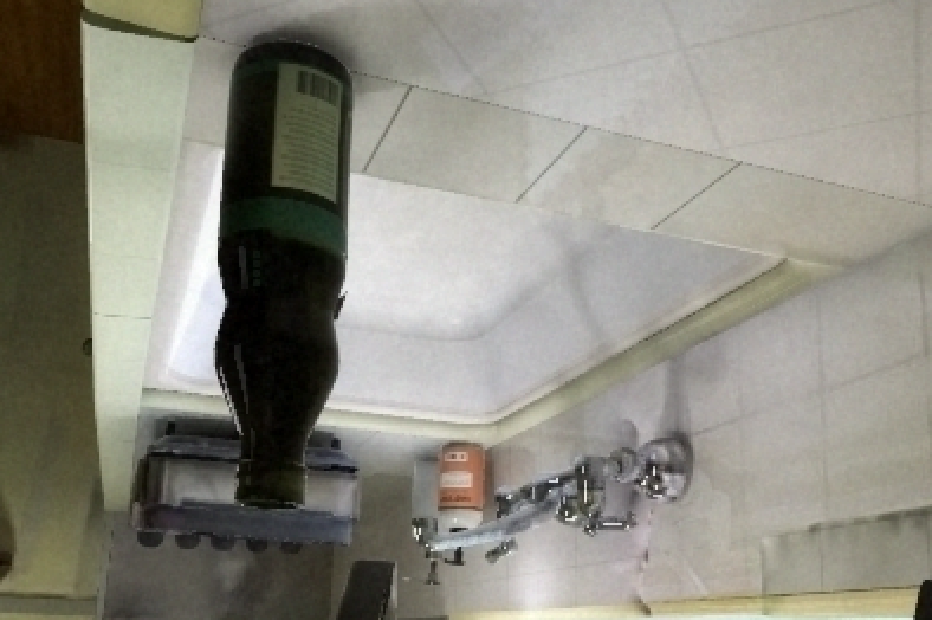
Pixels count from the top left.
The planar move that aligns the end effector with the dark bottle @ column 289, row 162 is 11.7 cm to the left and 6.5 cm up.
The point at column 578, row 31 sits 39.2 cm from the gripper's fingertips.
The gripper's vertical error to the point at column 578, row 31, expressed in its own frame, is 12.7 cm up.
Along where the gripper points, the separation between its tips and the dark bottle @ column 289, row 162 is 34.2 cm.
